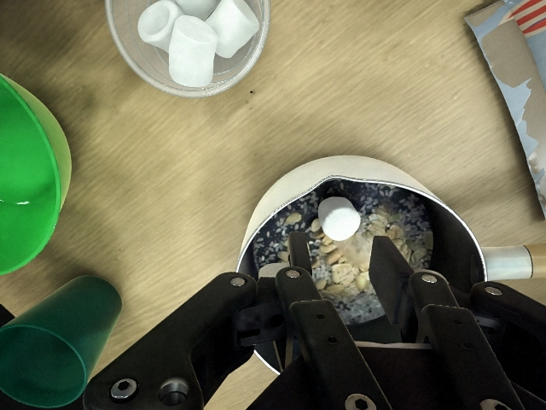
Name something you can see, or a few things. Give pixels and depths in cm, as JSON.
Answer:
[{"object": "dark green cup", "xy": [42, 348], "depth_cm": 30.9}, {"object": "white marshmallow", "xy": [183, 49], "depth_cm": 21.4}]

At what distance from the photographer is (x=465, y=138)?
0.917 feet

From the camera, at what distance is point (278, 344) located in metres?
0.12

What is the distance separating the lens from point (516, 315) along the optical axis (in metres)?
0.11

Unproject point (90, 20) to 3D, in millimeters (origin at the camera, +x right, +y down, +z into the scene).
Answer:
(-131, -133, 264)

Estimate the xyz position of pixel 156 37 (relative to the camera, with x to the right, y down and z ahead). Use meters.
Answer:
(-0.072, -0.104, 0.228)

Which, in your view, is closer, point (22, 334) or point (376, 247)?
point (376, 247)

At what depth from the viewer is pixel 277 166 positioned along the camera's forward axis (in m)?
0.29

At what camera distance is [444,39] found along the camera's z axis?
0.26m

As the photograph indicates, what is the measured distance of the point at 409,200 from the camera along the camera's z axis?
292 mm

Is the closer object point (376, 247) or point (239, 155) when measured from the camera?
point (376, 247)

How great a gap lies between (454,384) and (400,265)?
0.06 m

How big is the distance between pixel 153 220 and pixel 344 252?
16.4 cm

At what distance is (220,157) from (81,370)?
20.8 centimetres

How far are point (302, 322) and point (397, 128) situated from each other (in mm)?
225

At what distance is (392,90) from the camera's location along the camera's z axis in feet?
0.89

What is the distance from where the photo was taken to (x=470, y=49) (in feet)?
0.85

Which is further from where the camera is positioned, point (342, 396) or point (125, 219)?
point (125, 219)
